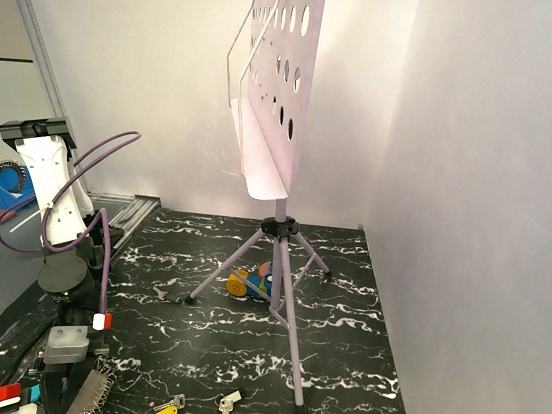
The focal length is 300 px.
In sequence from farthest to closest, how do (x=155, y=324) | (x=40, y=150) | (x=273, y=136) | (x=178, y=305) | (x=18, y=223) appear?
1. (x=18, y=223)
2. (x=178, y=305)
3. (x=155, y=324)
4. (x=40, y=150)
5. (x=273, y=136)

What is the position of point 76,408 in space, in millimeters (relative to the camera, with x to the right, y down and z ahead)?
(-313, 316, 474)

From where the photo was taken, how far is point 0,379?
1.825 feet

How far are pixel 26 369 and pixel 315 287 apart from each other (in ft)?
2.02

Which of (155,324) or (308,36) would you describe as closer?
(308,36)

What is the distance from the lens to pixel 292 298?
0.52 meters

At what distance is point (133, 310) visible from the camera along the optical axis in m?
0.69

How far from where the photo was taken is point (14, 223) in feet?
3.10

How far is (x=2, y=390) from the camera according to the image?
0.28 meters

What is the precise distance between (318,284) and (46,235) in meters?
0.59

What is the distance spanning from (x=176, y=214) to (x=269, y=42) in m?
0.77

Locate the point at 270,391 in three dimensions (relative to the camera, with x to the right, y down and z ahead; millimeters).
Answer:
(-9, 339, 553)

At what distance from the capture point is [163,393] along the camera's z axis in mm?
542

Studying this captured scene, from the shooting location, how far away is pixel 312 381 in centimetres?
57.2

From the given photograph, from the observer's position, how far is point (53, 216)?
0.49 metres

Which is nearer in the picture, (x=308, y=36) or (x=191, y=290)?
(x=308, y=36)

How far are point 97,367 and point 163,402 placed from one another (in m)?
0.15
